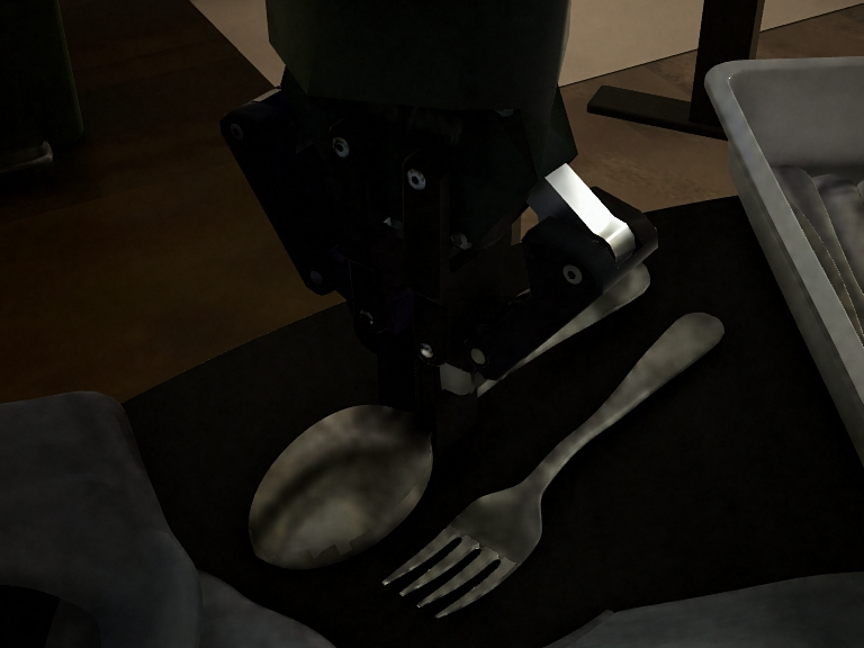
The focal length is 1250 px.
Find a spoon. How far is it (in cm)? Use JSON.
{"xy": [379, 462], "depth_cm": 35.1}
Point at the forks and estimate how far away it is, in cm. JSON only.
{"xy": [520, 522], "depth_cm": 35.6}
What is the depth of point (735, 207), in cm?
49.2
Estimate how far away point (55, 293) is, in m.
1.689
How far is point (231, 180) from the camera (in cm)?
191.6
